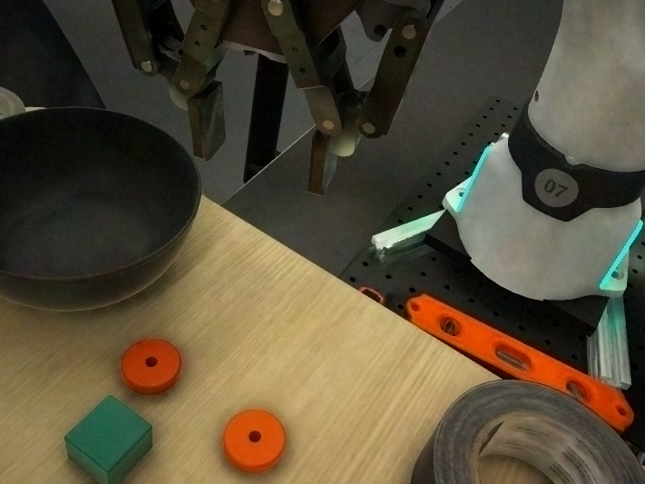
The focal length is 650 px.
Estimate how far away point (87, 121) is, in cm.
49.7
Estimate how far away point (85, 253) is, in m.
0.47
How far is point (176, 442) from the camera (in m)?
0.39
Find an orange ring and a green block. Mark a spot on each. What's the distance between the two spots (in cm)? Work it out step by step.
Orange ring: pixel (262, 459), depth: about 37.8 cm
Green block: pixel (110, 439), depth: about 35.6 cm
Offset across the image: about 8.3 cm
Depth offset = 37.8 - 35.6 = 2.2 cm
Total distance = sqrt(offset across the image^2 + depth offset^2) = sqrt(8.3^2 + 2.2^2) = 8.6 cm
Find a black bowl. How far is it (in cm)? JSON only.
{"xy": [84, 183], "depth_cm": 51.3}
